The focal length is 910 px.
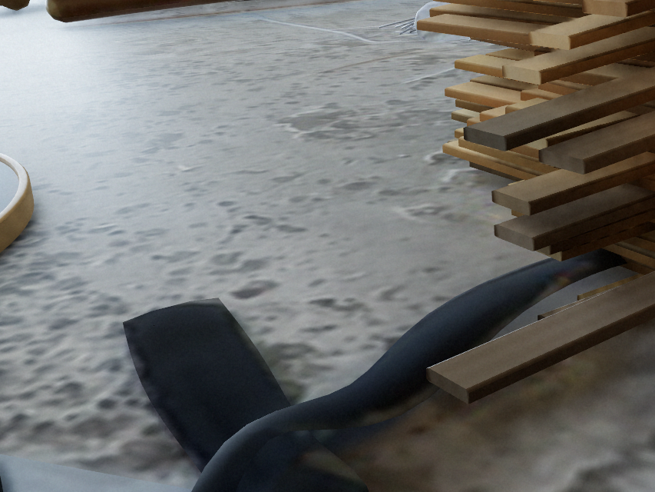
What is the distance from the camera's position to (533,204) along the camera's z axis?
0.707 feet

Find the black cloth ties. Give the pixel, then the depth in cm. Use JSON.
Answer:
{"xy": [190, 341], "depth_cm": 25.1}

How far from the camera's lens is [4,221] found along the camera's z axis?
0.344 meters

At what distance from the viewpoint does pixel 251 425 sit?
0.610 feet

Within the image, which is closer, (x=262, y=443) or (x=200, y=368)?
(x=262, y=443)

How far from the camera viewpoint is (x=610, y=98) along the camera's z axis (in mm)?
217

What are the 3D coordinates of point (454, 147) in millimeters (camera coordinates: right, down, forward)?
(45, -35, 323)

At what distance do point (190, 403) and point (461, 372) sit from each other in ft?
0.218

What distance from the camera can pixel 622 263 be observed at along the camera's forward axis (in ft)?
0.894

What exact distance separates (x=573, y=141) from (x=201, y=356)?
10.9cm

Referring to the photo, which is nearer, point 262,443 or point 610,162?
point 262,443

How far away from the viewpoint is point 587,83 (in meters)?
0.254

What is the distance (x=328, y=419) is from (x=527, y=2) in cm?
16.1

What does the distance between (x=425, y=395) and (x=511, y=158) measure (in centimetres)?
10.8

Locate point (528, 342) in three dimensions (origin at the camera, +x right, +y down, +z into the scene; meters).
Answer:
(0.046, 0.022, 0.207)

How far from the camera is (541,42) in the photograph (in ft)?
0.754

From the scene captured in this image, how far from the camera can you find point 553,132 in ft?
0.676

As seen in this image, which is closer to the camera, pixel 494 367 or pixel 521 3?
pixel 494 367
